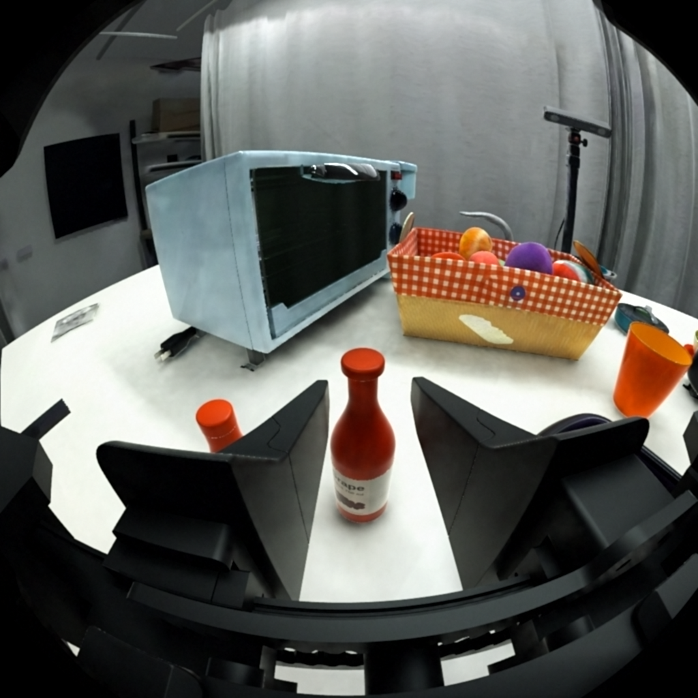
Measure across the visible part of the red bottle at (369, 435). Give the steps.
Physical size ≈ 2.9 cm
Edges: (331, 435), (394, 435)
Size in the image = 394 - 331 = 63 px
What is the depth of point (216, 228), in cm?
21.6
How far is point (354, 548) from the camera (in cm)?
14.2
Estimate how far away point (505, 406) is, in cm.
23.3
